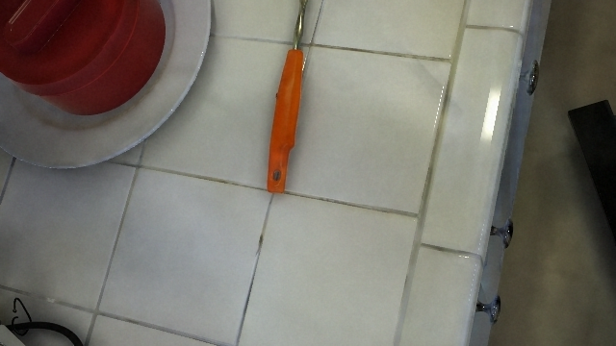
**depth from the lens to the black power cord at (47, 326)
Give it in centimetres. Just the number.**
51

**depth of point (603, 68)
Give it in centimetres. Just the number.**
137

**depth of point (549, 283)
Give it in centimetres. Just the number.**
130

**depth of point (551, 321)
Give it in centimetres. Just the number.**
128

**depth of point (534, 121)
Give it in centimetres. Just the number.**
138

